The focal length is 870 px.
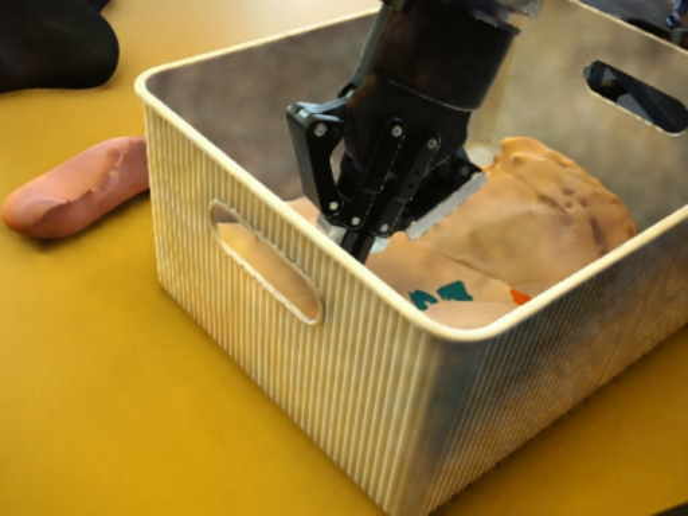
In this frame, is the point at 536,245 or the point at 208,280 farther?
the point at 536,245

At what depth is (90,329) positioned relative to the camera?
1.955ft

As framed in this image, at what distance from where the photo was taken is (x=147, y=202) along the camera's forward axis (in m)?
0.716

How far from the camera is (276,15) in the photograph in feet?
3.376

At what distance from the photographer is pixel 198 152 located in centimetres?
50.8

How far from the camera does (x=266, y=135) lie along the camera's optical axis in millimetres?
647

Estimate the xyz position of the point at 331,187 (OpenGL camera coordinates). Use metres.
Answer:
(-0.007, 0.039, -0.483)

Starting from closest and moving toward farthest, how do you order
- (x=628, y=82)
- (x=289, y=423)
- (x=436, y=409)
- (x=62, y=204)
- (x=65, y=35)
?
(x=436, y=409), (x=289, y=423), (x=62, y=204), (x=65, y=35), (x=628, y=82)

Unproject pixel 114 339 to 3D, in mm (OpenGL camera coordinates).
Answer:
(-155, -55, -591)

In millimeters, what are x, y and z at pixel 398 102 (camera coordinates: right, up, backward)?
(30, 85, -479)

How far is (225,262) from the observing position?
535 mm

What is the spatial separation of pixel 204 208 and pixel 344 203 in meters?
0.089

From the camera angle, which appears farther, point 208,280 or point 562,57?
point 562,57

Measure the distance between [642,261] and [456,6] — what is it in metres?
0.181

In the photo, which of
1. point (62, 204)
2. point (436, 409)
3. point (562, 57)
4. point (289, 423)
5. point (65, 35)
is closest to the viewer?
point (436, 409)

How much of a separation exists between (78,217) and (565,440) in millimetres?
385

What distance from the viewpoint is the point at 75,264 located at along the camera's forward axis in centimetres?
64.8

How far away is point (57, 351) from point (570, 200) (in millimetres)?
398

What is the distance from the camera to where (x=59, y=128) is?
2.594 feet

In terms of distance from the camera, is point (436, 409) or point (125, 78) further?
point (125, 78)

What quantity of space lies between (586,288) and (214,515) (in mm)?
241

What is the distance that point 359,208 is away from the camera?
0.499 m

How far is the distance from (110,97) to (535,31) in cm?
40.2
